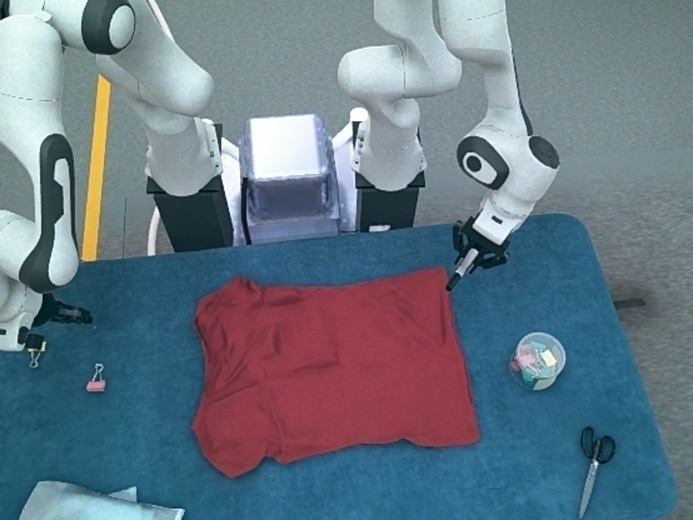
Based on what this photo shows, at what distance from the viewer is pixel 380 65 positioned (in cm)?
143.9

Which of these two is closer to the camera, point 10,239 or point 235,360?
point 10,239

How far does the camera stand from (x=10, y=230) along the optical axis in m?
1.174

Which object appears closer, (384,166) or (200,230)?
(384,166)

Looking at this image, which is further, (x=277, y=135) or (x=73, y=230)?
(x=277, y=135)

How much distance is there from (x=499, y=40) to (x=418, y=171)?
1.939 feet

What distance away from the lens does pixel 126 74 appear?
4.725 ft

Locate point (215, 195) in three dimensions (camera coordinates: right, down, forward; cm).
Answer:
(-32.4, -16.0, 180.2)

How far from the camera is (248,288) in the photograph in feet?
5.268

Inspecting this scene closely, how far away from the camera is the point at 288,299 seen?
1598mm

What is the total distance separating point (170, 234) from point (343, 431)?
2.443ft

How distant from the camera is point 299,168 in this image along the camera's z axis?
5.831ft

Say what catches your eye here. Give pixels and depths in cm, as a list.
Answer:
- scissors (586,499): 140.6 cm

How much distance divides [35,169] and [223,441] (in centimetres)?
64.3

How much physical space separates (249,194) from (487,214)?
2.350 feet

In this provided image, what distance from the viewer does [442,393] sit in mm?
1503

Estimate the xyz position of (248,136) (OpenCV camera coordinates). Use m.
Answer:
(-0.247, -0.311, 1.827)

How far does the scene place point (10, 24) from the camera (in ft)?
3.482
